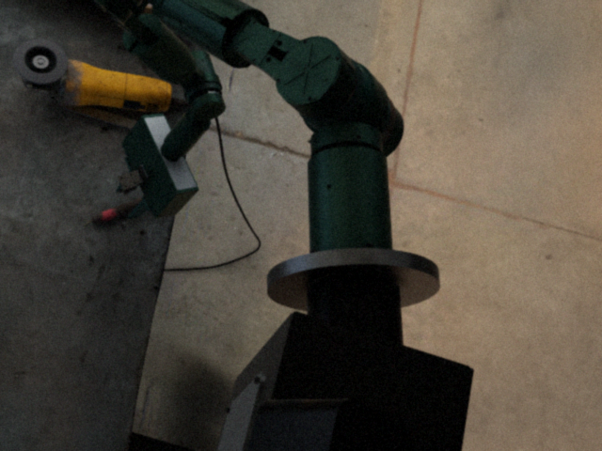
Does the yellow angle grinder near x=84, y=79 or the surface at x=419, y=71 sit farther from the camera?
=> The surface at x=419, y=71 is farther.
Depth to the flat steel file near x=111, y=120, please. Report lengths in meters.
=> 1.57 meters, roughly.
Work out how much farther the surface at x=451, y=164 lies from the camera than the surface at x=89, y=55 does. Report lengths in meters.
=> About 1.24 meters.
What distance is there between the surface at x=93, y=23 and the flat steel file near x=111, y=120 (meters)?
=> 0.23 meters
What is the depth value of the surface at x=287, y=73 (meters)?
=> Close to 0.82 meters.
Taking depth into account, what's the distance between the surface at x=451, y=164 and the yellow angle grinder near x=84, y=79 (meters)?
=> Best guess: 1.63 meters.
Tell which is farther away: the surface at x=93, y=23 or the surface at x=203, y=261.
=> The surface at x=203, y=261 is further away.
